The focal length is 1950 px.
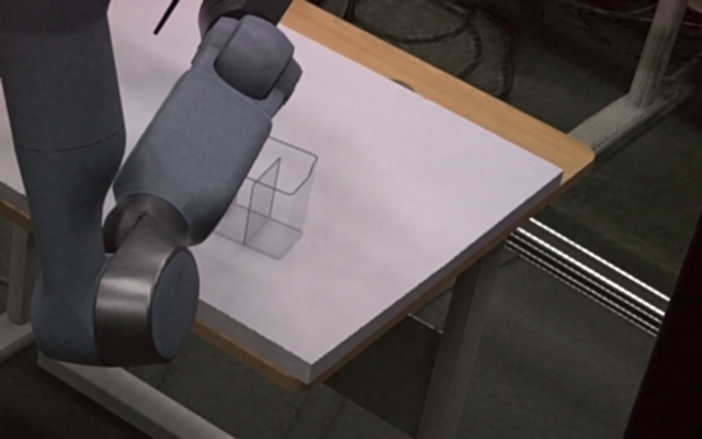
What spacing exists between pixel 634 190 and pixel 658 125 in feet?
0.79

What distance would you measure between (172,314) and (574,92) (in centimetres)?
225.6

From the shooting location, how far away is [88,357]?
1562mm

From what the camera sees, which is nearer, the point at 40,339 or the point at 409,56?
the point at 40,339

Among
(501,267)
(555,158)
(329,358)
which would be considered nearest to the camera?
(329,358)

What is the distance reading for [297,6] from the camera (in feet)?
8.15

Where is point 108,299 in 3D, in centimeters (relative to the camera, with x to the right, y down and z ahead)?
(-19.2, 6.3, 154.0)

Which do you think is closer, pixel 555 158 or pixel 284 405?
pixel 555 158

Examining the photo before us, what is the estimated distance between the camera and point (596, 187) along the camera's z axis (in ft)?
11.41

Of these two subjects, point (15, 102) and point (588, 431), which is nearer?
point (15, 102)

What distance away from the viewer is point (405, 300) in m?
2.01

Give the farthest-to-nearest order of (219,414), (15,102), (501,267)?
(501,267)
(219,414)
(15,102)

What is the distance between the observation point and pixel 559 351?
308.2cm

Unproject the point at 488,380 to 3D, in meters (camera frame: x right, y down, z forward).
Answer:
(0.211, 0.246, 2.995)

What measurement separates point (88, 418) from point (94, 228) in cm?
127.5

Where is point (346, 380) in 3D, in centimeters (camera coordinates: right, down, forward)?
(-0.6, 20.9, 254.6)

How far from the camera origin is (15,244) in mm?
2775

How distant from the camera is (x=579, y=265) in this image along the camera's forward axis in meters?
3.19

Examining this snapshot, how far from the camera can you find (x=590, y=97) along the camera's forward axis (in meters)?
3.72

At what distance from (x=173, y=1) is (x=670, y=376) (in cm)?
166.4

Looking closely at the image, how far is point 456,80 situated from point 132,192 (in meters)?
0.82

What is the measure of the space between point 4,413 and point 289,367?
3.143 ft

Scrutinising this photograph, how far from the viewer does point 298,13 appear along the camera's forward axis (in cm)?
247.0
